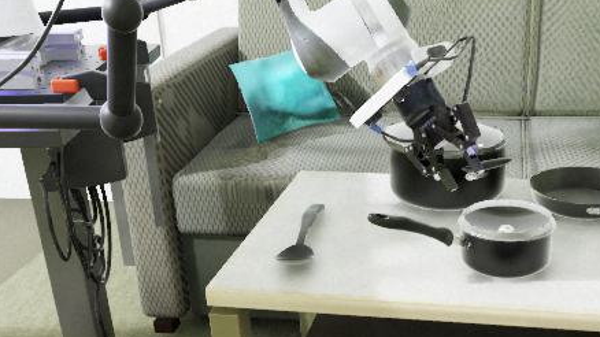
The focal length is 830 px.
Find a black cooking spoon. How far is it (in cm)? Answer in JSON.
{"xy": [307, 221], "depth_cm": 143.3}
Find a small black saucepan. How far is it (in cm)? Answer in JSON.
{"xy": [529, 251], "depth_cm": 125.2}
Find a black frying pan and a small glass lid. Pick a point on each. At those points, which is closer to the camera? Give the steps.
Black frying pan: pixel (545, 188), depth ≈ 161.2 cm
Small glass lid: pixel (519, 215), depth ≈ 134.5 cm
Comparison: 134.5 < 161.2
Closer: small glass lid
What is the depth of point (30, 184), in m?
1.299
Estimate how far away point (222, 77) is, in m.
2.229
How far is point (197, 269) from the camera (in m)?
2.001
